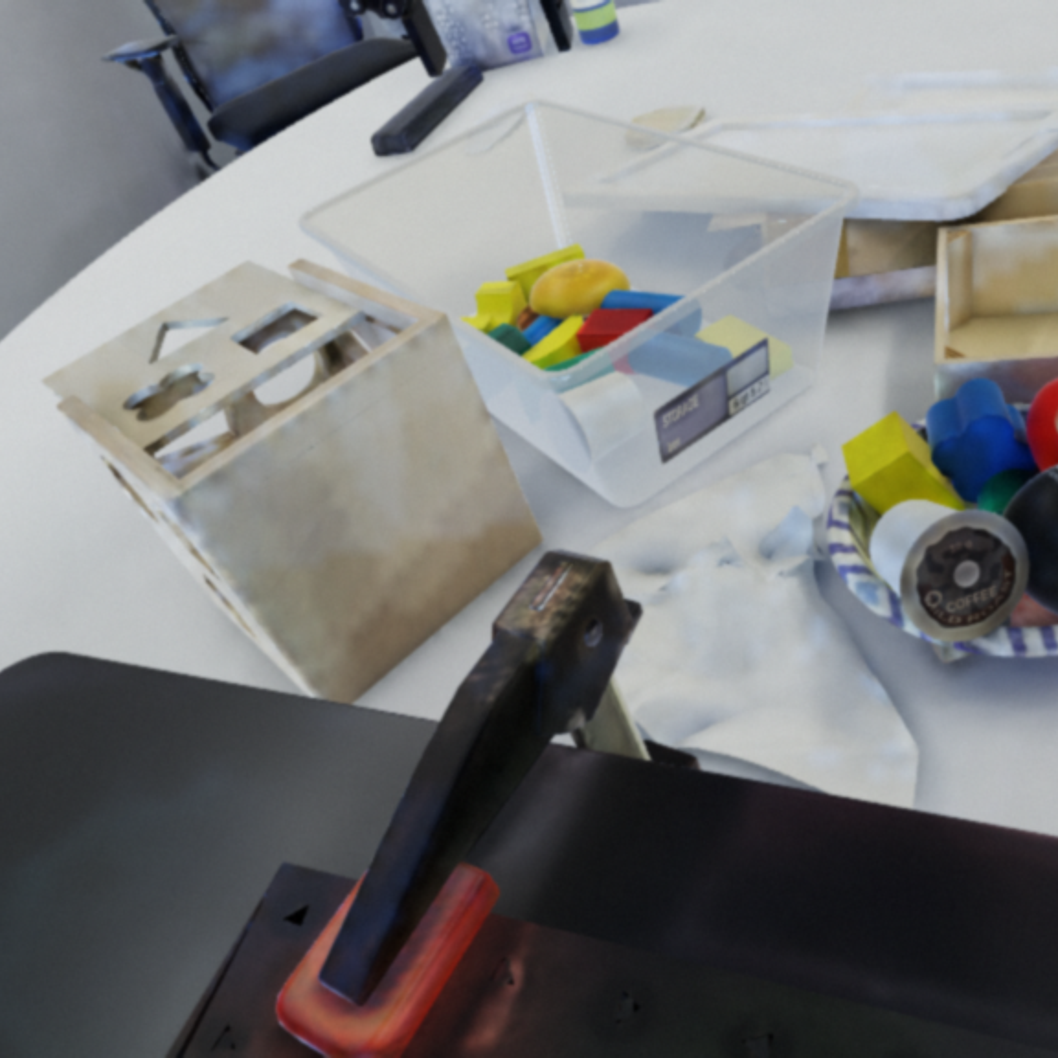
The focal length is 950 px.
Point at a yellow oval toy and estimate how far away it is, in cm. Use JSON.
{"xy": [594, 276], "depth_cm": 63.7}
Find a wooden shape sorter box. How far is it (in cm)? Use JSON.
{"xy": [283, 533], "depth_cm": 40.3}
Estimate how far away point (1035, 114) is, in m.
0.640
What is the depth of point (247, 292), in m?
0.516
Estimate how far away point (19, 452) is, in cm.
73.3
